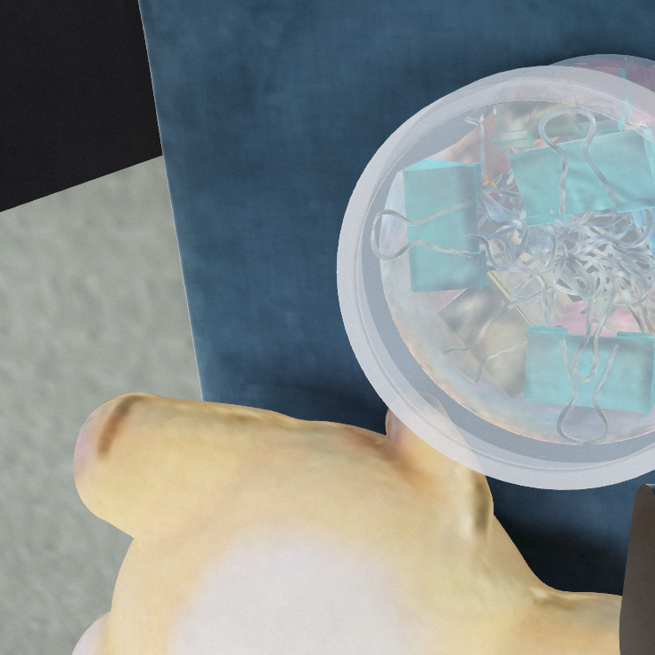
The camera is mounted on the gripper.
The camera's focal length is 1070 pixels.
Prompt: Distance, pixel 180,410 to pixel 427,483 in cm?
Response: 7.1

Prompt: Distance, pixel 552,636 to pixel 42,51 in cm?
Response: 34.3

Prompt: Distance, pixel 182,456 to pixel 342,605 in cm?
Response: 5.9

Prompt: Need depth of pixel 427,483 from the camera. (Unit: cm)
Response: 29.6

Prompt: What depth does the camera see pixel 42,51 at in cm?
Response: 48.5

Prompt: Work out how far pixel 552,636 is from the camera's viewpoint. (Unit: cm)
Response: 28.8

